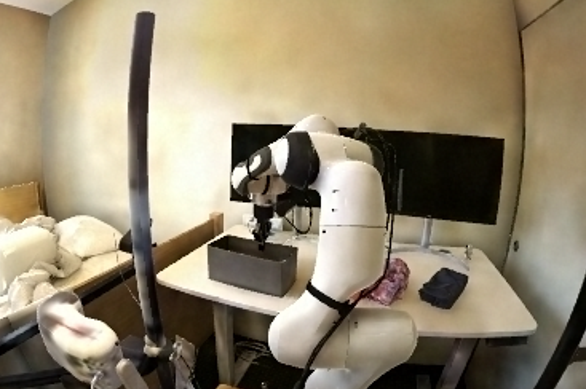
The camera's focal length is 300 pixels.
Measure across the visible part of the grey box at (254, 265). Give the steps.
True size ~ 31.2 cm
Edge pixels: (207, 257), (296, 273)
Size in the image = sqrt((296 - 207)**2 + (273 - 257)**2) = 90 px
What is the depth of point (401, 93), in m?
1.306
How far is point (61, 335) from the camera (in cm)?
34.3
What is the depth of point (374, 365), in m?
0.382
